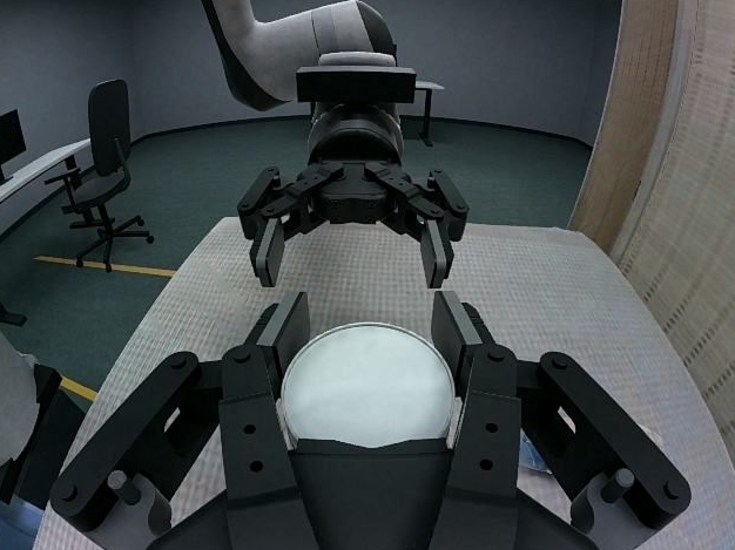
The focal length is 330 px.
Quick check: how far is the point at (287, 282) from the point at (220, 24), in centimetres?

30.2

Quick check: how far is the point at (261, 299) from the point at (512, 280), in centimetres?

32.1

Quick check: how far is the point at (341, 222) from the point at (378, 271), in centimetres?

20.6

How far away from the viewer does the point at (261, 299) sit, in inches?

14.6

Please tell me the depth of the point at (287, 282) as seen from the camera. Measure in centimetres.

39.8

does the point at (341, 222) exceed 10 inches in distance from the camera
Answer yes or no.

No

